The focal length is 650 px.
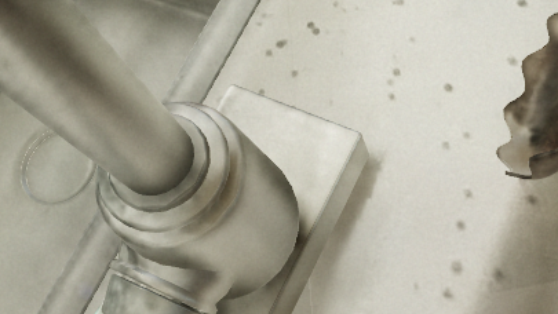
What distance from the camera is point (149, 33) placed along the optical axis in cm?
34.5

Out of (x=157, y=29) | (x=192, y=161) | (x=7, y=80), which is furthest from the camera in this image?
(x=157, y=29)

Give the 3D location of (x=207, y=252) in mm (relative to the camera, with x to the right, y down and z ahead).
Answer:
(-17, 23, 155)

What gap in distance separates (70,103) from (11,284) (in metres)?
0.233

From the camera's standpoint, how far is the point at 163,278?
162 millimetres

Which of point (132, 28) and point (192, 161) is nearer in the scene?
point (192, 161)

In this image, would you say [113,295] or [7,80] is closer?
[7,80]

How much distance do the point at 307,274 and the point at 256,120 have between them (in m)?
0.052

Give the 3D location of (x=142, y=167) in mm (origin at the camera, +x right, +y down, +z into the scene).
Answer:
(-27, 2, 132)

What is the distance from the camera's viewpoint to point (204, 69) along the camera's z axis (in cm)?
24.4

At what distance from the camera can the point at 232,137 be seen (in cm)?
15.5

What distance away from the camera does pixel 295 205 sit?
7.43 inches

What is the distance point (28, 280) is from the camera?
307mm

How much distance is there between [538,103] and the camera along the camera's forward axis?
145 mm

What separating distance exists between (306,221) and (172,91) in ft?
0.261

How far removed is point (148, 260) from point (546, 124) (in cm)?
9.9

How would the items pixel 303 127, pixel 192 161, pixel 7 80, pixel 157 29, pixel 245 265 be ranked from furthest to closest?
1. pixel 157 29
2. pixel 303 127
3. pixel 245 265
4. pixel 192 161
5. pixel 7 80

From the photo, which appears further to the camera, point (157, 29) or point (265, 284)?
point (157, 29)

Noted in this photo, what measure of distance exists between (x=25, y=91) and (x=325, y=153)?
0.118 m

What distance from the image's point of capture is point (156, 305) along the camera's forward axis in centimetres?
16.1

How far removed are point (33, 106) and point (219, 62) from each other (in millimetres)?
144

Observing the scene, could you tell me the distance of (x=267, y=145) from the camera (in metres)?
0.209

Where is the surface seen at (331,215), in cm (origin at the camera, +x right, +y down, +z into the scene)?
(1.6, 1.8, 20.6)
